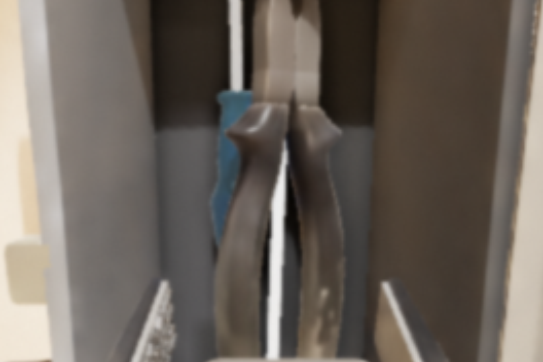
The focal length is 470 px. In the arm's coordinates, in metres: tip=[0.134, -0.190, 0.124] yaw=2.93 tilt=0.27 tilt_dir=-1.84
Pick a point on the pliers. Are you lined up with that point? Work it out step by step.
Pliers: at (284, 101)
Spot straight below the gripper: (269, 257)
Gap right in the picture ≈ 0.006 m
Gap up in the picture ≈ 0.074 m
Picture right, in the arm's axes = (cos(yaw), sin(yaw)) = (cos(2.93), sin(2.93)) = (-0.978, 0.210)
Picture up, in the arm's axes = (-sin(yaw), cos(yaw)) = (-0.210, -0.978)
Move = gap right × picture right + gap up × picture up = 0.006 × (-0.978, 0.210) + 0.074 × (-0.210, -0.978) = (-0.021, -0.071) m
Goal = tip + move = (0.134, -0.190) + (-0.021, -0.071) = (0.113, -0.261) m
Distance to move = √((-0.021)² + (-0.071)²) = 0.074 m
Lined up (within 0.02 m)? 0.074 ≥ 0.02, so no
